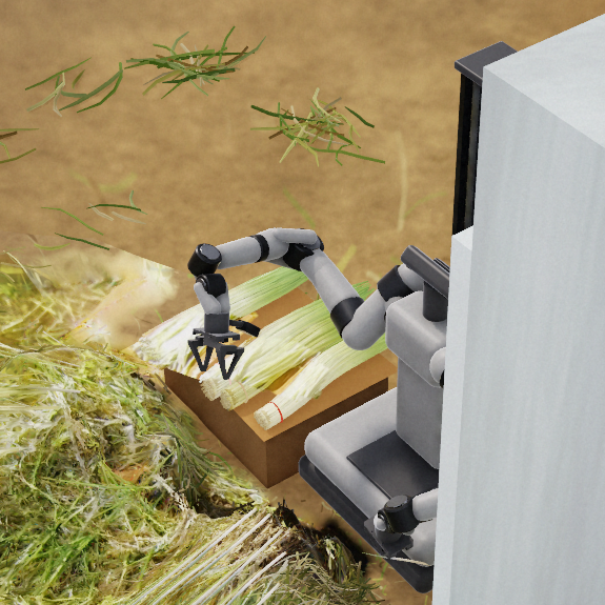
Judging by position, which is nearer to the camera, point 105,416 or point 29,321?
point 105,416

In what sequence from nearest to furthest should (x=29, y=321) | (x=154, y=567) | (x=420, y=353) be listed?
(x=420, y=353), (x=154, y=567), (x=29, y=321)

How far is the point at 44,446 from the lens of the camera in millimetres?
4180

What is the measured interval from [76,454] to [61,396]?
146 mm

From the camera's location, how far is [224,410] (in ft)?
14.285

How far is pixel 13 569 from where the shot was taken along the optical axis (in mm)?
4065

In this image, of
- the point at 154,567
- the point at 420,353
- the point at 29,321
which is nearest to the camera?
the point at 420,353

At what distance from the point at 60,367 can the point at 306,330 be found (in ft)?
2.015

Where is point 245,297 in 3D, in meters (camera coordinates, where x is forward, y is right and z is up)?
(4.496, -0.145, 0.013)

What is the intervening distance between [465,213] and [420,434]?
586 mm

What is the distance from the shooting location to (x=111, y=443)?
4248 mm

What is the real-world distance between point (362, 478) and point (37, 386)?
32.55 inches

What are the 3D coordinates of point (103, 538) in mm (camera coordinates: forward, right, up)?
(4130, -467, -553)

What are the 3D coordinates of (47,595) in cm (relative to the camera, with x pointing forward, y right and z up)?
(407.0, -58.9, -67.7)

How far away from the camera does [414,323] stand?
3.835m

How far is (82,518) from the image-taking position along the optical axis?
4141 mm

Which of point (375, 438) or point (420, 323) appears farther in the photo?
point (375, 438)

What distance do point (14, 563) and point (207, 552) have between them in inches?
19.28

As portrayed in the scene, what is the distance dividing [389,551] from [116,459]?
33.04 inches

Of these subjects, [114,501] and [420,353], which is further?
[114,501]

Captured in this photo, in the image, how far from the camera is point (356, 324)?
3987 mm

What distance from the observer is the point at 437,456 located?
402.5 cm

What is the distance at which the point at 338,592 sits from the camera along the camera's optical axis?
3.948 meters
